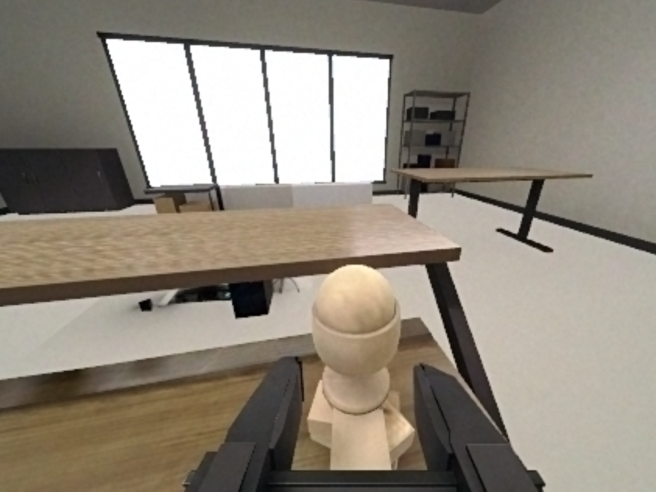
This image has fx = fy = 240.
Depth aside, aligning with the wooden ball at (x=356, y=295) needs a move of zero centimetres to the left and four centimetres up.
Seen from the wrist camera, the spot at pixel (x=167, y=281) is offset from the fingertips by fifteen centimetres to the left.
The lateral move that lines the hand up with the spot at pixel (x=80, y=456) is twenty-one centimetres to the left.
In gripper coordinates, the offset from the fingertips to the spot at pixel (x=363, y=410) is zero centimetres to the right, four centimetres down and one centimetre forward.
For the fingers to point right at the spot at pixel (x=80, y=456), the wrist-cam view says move down.
